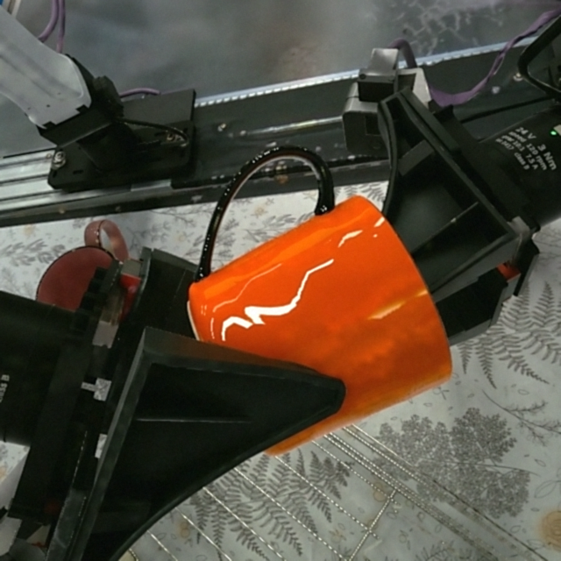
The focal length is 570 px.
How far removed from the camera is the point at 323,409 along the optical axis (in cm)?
21.2

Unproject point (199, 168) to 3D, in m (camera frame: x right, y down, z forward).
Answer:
(-0.100, -0.138, 0.708)

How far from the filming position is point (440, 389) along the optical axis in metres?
0.520

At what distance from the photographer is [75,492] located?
180 mm

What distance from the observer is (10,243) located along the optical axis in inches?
29.15

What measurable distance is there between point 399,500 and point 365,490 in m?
0.030

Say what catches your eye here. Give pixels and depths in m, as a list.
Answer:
- metal wire dish rack (395, 487): 0.467 m
- orange cup (272, 295): 0.215 m

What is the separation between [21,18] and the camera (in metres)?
0.943

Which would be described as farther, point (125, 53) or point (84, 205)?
point (125, 53)

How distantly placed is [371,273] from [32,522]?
0.500ft

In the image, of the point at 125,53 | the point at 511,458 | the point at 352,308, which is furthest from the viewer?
the point at 125,53

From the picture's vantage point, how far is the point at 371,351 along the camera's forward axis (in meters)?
0.211

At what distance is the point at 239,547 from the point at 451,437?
8.31 inches

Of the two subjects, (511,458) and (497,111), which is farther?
(511,458)

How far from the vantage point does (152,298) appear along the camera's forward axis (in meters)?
0.283

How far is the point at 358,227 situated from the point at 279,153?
4.6cm

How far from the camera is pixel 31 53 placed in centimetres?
49.6

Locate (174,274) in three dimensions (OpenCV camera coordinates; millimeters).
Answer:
(-52, -3, 282)
